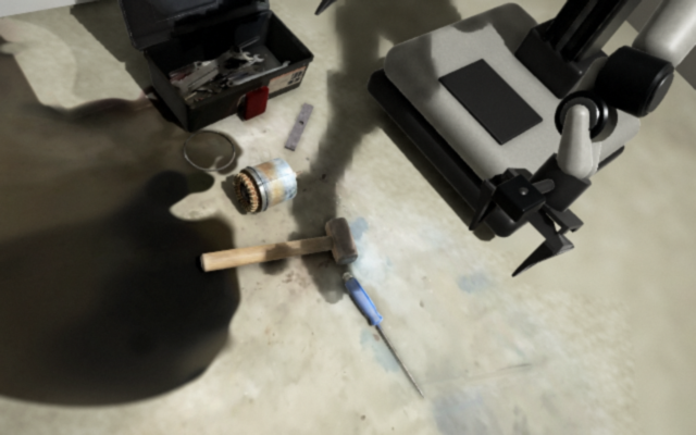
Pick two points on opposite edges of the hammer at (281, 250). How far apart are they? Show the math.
Physical size ≈ 29.5 cm
Endpoints: (201, 264), (353, 239)
Apparent size = sqrt((353 - 201)^2 + (264 - 239)^2) = 154 px
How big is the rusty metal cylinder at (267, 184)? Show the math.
Physical size ≈ 14.3 cm
Endpoints: (236, 195), (302, 173)
Apparent size = sqrt((302 - 236)^2 + (195 - 173)^2) = 70 px
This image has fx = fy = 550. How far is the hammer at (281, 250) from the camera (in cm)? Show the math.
Distance = focal length * physical size / apparent size = 550 * 29.5 / 154 = 105.4 cm
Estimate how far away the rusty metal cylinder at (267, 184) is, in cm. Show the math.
Distance = focal length * physical size / apparent size = 550 * 14.3 / 70 = 112.4 cm
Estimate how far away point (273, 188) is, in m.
1.065
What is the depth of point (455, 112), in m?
1.153
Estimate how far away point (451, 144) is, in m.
1.178
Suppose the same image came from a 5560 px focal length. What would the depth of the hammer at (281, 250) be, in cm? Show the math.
Distance = focal length * physical size / apparent size = 5560 * 29.5 / 154 = 1065.1 cm
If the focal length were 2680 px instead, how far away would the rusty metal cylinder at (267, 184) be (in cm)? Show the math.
Distance = focal length * physical size / apparent size = 2680 * 14.3 / 70 = 547.5 cm
